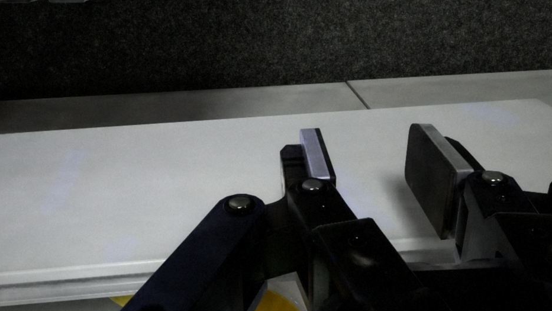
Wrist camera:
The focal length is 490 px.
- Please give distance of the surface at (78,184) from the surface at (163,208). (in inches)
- roughly 2.0 inches
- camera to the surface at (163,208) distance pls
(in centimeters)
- roughly 20.3 centimeters
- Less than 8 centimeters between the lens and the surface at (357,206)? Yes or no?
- no
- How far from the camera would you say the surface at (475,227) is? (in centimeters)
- roughly 11.4 centimeters
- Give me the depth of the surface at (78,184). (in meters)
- roughly 0.227 meters
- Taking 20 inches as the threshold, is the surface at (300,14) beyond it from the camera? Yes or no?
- yes
